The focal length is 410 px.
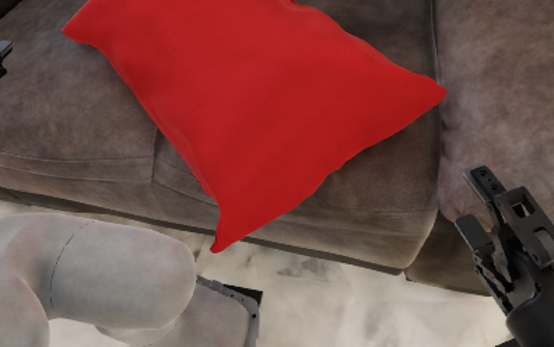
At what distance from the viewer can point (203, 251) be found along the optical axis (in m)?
1.08

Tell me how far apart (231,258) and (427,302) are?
1.573ft

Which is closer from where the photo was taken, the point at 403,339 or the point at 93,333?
the point at 403,339

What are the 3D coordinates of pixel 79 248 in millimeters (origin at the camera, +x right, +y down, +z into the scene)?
(-208, 77, 467)

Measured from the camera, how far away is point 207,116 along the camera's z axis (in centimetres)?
57.5

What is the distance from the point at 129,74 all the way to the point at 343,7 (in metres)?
0.43

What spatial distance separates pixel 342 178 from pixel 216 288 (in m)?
0.31

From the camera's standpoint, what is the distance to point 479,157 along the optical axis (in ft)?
1.78

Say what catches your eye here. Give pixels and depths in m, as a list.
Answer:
- red pillow [182,55]: 0.623 m

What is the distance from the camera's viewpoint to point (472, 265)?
29.95 inches

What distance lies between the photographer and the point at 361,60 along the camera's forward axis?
0.56 metres

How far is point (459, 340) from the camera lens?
0.91m

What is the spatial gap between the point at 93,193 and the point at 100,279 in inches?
16.78

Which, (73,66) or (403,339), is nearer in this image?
(73,66)

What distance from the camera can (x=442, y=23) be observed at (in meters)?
0.73

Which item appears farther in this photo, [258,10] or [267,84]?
[258,10]

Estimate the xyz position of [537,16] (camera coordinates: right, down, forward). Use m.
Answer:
(0.414, -0.249, 0.601)

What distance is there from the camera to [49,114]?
0.77 meters
